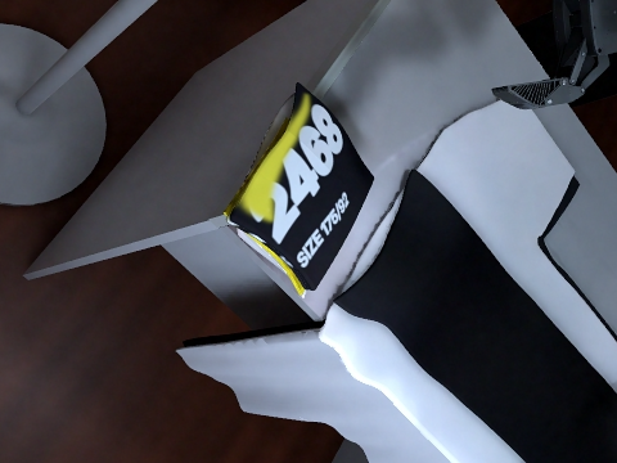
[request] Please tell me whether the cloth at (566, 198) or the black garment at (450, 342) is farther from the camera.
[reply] the cloth
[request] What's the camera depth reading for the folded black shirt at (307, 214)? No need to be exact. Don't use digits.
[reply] seventy-six centimetres
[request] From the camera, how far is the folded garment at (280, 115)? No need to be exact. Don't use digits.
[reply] seventy-eight centimetres
